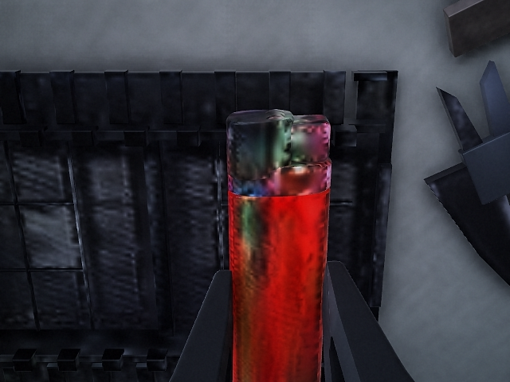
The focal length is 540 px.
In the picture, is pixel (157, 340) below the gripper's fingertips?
Yes.
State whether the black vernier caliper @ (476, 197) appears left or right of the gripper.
Right.
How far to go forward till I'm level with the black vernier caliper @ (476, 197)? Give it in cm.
About 2.9 cm.
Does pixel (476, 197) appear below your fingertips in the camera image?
No.
